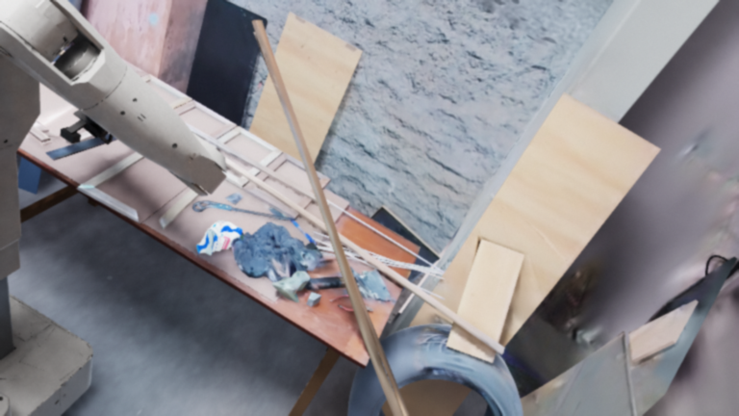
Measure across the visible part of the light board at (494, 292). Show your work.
Physical span ~ 15.9 cm
Edges: (466, 283), (511, 298)
Span in pixels = sqrt((511 - 466)**2 + (298 - 283)**2) = 47 px
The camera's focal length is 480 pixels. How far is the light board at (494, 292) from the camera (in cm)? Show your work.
Distance = focal length * physical span / span in pixels = 480 * 15.9 / 47 = 162.4 cm
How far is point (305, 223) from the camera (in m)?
1.635
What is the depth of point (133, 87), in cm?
82.9
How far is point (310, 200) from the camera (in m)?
1.712
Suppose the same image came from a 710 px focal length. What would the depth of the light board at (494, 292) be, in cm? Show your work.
Distance = focal length * physical span / span in pixels = 710 * 15.9 / 47 = 240.2 cm
